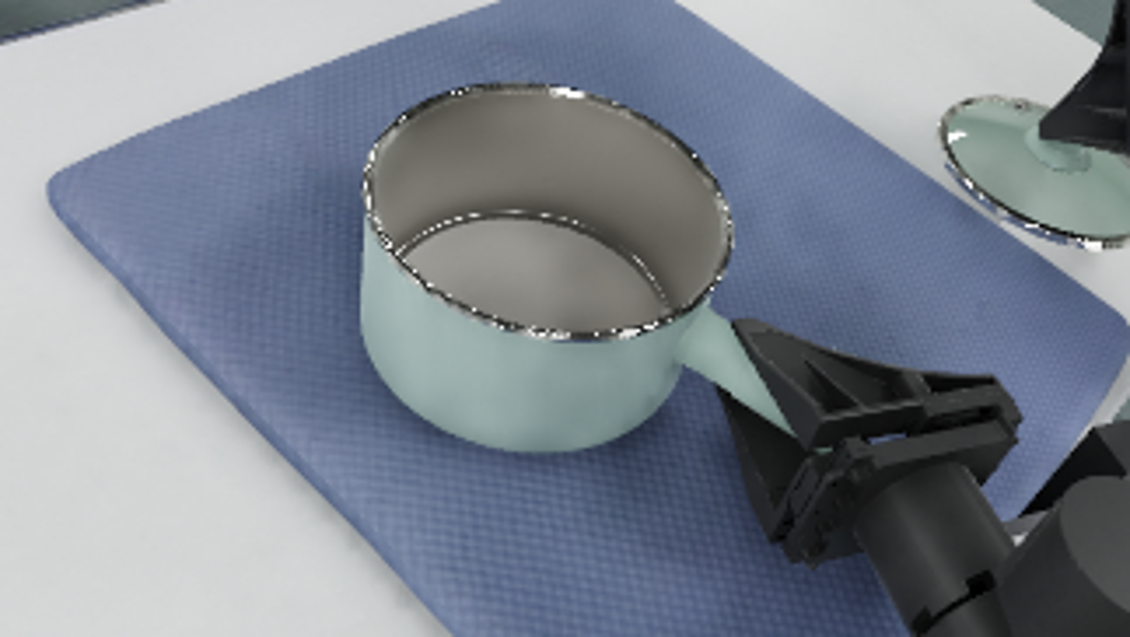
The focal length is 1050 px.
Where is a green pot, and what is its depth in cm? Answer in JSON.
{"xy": [526, 229], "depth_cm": 58.6}
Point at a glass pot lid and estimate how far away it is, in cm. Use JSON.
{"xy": [991, 152], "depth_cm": 73.2}
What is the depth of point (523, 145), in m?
0.559
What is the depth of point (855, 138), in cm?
74.3
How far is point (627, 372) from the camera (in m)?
0.464
